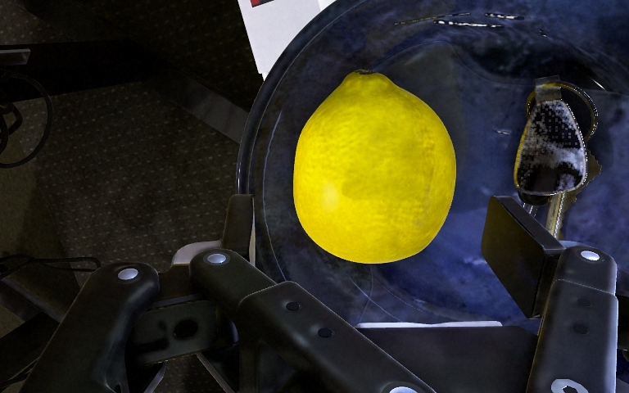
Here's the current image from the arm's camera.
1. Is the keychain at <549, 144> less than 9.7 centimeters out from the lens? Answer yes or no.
no
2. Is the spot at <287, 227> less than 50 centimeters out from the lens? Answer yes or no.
yes
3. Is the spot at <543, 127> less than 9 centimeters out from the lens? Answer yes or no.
no
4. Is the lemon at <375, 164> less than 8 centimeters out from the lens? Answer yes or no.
no
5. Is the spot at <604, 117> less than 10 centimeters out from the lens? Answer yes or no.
no
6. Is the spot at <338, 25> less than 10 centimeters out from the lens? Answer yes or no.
no
